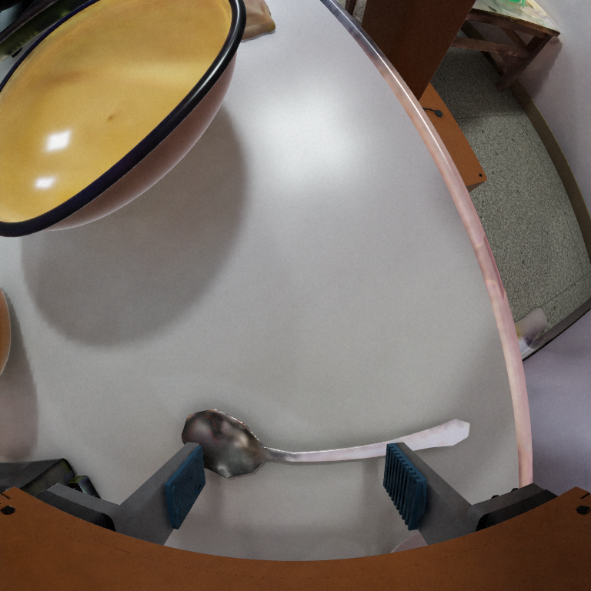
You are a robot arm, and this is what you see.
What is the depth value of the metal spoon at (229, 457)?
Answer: Approximately 0.157 m
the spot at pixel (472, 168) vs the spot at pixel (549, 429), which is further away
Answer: The spot at pixel (472, 168)
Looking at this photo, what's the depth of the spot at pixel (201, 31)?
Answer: Approximately 0.136 m
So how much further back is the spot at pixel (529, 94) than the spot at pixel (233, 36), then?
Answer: Approximately 0.822 m
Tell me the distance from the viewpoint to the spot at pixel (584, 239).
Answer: Approximately 0.957 m
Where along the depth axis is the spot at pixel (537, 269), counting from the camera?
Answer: Approximately 0.951 m
